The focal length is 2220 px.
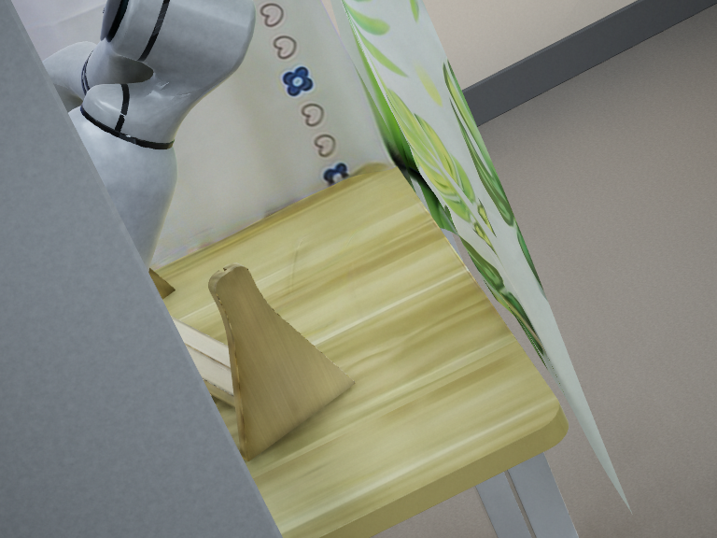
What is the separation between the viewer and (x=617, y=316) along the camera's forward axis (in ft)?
11.346

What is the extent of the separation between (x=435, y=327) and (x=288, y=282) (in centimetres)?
23.7

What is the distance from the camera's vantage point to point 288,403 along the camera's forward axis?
2.187 metres

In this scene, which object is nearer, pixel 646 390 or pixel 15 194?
pixel 15 194

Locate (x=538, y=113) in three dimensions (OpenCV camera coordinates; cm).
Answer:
(32.8, -28.4, 405.7)

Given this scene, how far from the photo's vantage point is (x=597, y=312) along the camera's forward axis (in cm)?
348.5

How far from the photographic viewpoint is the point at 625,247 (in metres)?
3.603

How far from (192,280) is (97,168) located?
0.697 meters

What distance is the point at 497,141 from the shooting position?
402.8 cm

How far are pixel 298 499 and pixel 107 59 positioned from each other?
48.1 centimetres

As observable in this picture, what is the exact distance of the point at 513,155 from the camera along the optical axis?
396.6 centimetres

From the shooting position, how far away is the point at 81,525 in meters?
1.700

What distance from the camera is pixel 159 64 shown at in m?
1.819

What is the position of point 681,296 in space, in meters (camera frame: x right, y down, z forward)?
(0.499, 0.043, 3.440)

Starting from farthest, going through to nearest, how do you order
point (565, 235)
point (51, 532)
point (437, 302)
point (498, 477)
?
point (565, 235) → point (498, 477) → point (437, 302) → point (51, 532)

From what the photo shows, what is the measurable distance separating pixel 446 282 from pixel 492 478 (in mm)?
458

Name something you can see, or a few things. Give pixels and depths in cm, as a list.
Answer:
- light wooden stand (262, 348): 215.3 cm

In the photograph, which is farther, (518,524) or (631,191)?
(631,191)
